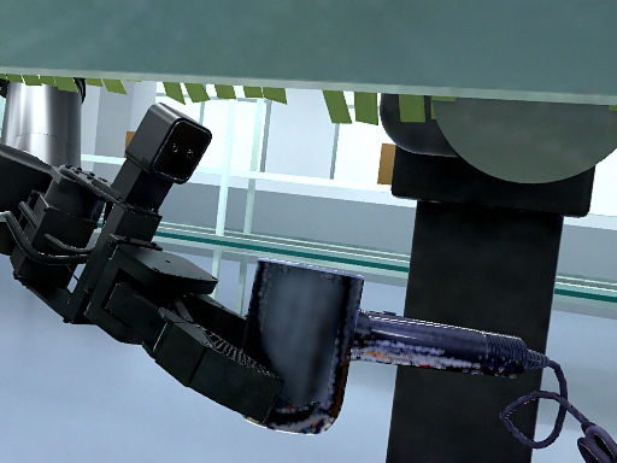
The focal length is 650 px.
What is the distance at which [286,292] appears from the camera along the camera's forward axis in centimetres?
38.1

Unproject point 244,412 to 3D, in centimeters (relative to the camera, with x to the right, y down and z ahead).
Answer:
(-3.7, 10.3, 36.6)

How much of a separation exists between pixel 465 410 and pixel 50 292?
426 mm

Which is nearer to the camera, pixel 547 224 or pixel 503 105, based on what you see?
pixel 503 105

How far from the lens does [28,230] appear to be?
0.509 m

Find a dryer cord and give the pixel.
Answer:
[563,408]

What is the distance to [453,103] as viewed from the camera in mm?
259

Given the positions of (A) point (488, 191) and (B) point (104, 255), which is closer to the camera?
(B) point (104, 255)

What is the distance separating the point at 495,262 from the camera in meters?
0.659

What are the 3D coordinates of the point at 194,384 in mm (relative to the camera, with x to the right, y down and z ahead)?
(-65, 87, 367)

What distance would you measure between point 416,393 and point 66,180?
0.417m

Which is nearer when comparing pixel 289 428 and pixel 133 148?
pixel 289 428

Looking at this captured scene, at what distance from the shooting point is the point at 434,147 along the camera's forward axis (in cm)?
54.5

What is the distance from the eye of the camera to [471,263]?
26.27 inches

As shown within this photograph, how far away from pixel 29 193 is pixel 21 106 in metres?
0.150

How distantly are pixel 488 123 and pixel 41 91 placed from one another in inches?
20.74

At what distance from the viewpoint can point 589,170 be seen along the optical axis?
0.592 meters

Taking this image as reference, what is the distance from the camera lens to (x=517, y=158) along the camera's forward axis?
25.3cm

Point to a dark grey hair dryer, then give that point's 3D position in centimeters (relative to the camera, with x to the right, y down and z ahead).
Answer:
[316, 339], at (0.5, 6.3, 37.8)
